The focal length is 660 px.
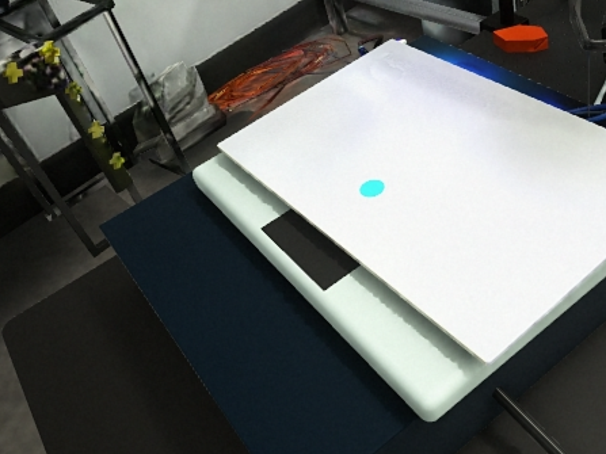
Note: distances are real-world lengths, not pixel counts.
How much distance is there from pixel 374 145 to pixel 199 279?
0.701 ft

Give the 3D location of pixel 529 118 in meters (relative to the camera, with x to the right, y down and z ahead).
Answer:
(0.217, -0.104, 0.617)

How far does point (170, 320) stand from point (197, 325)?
0.030 metres

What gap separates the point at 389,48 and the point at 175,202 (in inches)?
12.07

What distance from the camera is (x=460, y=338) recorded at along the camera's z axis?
467 millimetres

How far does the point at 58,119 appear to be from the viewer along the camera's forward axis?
2229 mm

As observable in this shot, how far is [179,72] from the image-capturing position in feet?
7.151

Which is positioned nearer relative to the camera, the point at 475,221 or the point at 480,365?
the point at 480,365

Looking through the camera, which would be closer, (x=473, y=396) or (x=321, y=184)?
(x=473, y=396)

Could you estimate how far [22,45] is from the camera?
2.062 m

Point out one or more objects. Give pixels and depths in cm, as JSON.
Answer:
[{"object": "silver laptop", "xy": [492, 191], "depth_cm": 56.1}]

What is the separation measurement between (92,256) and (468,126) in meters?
1.652

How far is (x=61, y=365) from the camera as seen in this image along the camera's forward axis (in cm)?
75.3

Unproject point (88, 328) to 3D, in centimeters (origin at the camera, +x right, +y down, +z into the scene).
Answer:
(-24.0, 11.4, 78.2)

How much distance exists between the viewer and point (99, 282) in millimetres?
833

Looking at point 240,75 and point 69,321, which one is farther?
point 240,75

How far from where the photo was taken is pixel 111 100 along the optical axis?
2314 millimetres

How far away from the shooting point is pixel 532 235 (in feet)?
1.690
